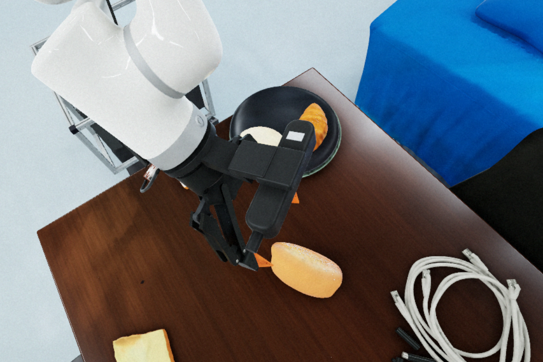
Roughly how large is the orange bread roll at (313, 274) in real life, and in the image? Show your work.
Real size ~ 13.3 cm
Endpoints: (271, 255), (339, 286)
Size in pixels = sqrt((339 - 271)**2 + (286 - 255)**2) = 75 px
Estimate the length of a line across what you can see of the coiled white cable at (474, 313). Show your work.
Real size ~ 18.0 cm
Endpoints: (436, 361), (500, 283)
Size in pixels = sqrt((500 - 436)**2 + (361 - 283)**2) = 101 px
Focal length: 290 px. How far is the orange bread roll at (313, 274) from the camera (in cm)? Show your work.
Depth = focal length * real size / size in pixels = 290 * 13.3 / 75 = 51.4 cm
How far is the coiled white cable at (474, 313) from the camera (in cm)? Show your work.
Depth = focal length * real size / size in pixels = 290 * 18.0 / 101 = 51.7 cm
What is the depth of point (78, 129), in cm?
104.5
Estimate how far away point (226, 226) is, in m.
0.42
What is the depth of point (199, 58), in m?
0.24
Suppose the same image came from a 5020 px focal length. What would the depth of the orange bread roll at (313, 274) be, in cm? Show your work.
Depth = focal length * real size / size in pixels = 5020 * 13.3 / 75 = 890.2 cm
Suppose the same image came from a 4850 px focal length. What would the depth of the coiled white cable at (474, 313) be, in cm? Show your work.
Depth = focal length * real size / size in pixels = 4850 * 18.0 / 101 = 864.4 cm
